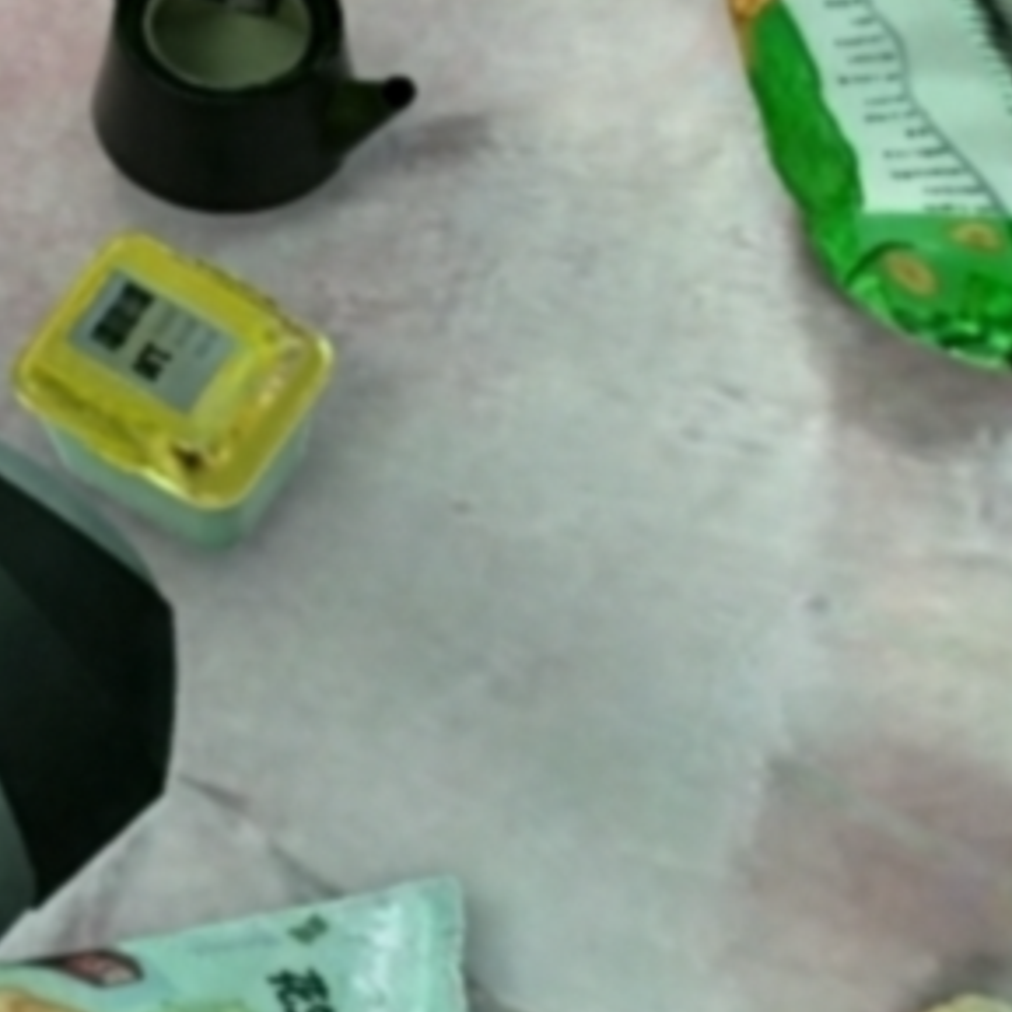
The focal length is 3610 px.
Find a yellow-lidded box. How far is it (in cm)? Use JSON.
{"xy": [190, 341], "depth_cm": 118.0}
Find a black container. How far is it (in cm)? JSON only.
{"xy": [187, 138], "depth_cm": 124.0}
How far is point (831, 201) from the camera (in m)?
1.29
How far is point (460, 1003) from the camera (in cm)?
112.9
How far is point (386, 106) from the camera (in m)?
1.24
